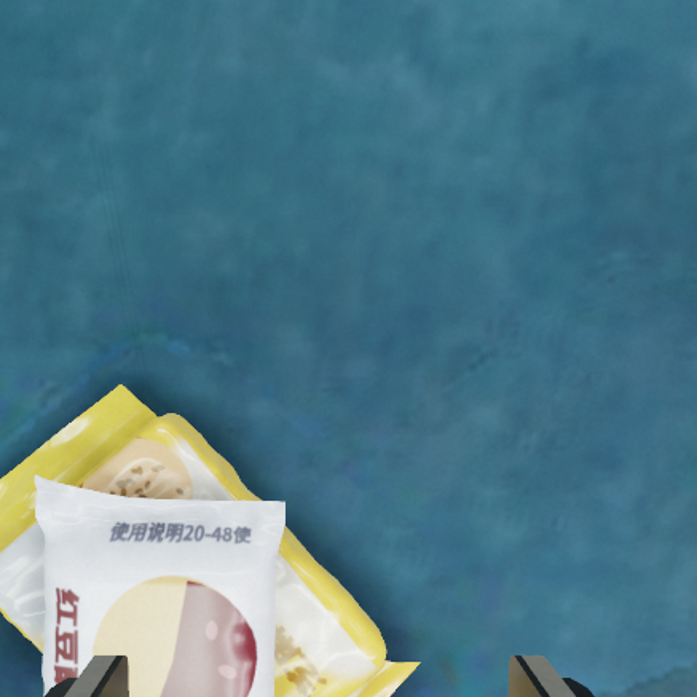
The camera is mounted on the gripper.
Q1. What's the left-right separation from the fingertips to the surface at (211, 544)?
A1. Left 3.4 centimeters.

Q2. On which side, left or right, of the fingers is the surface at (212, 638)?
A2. Left.

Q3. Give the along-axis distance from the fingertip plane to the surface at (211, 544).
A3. Around 6.9 centimeters.

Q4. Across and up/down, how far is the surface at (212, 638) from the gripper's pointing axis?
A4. Left 3.2 centimeters and down 1.1 centimeters.

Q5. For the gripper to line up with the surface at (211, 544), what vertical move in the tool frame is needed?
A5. Up 1.6 centimeters.

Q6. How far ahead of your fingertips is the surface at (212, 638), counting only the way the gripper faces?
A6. Around 6.0 centimeters.

